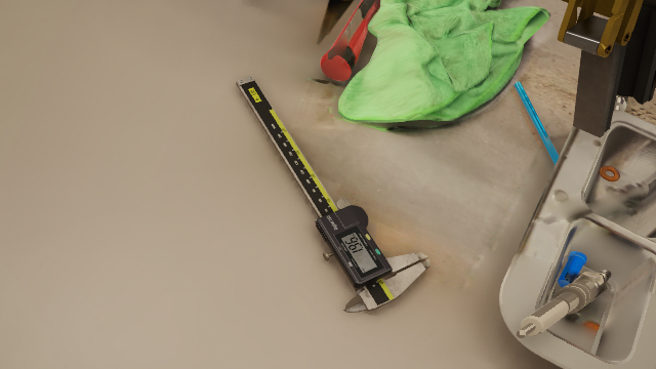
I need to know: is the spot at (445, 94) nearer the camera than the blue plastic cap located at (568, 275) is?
no
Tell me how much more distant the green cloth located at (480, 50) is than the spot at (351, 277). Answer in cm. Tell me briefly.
12.2 centimetres, approximately.
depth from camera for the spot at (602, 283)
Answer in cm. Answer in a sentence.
I'd say 43.8 centimetres.
